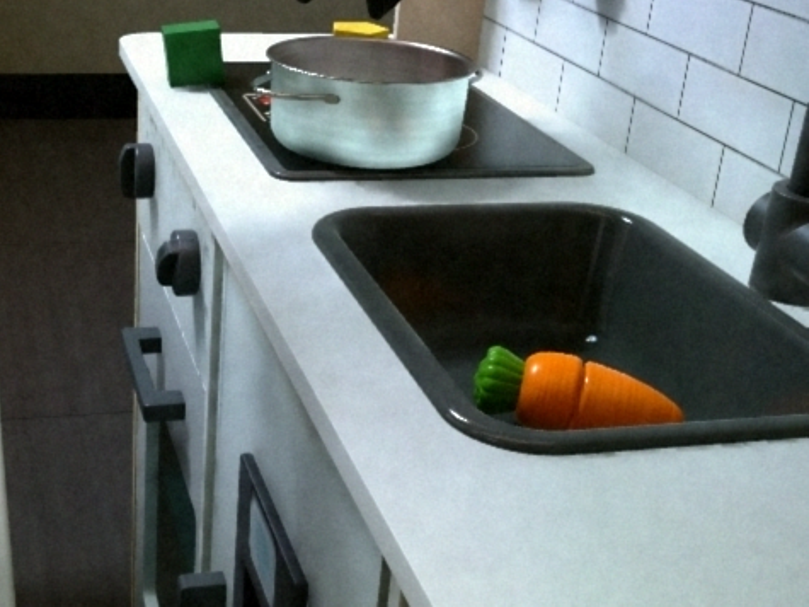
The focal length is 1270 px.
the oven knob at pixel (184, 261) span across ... 2.8 cm.
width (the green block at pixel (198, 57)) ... 3.8 cm.
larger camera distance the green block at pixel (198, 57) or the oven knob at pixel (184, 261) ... The green block.
